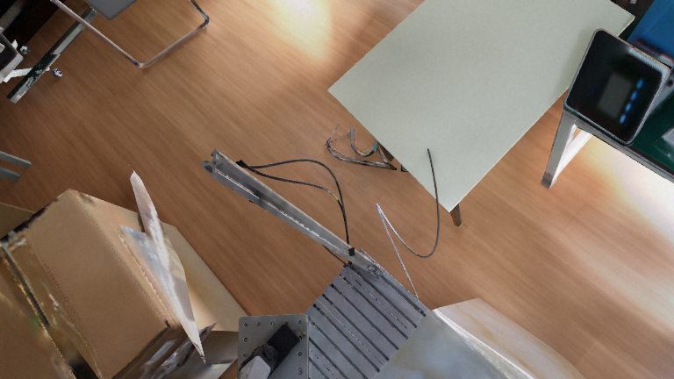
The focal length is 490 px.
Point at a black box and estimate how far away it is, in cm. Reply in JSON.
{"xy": [602, 99], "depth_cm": 136.1}
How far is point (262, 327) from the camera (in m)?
1.469
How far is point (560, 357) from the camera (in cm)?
177.9
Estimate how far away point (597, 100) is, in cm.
136.4
